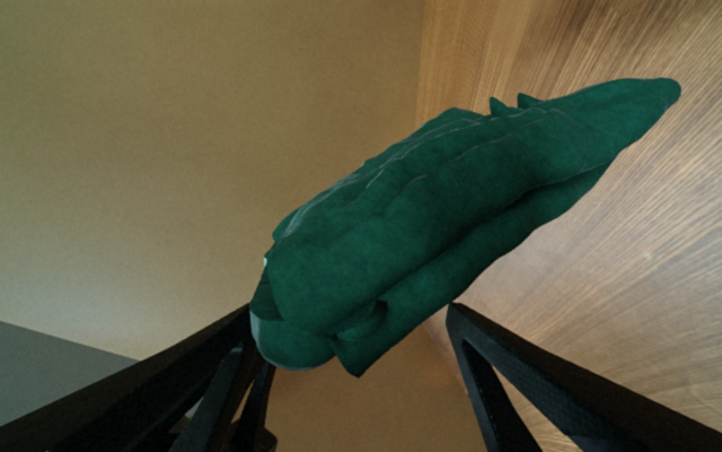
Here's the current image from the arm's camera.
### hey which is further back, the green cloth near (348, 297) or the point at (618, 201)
The point at (618, 201).

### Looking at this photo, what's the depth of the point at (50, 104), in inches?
9.3 in.

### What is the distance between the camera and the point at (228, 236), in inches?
16.9 in.

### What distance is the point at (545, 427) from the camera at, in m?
0.400 m.

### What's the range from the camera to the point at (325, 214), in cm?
7.9 cm.

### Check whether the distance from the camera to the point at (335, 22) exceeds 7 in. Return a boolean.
True

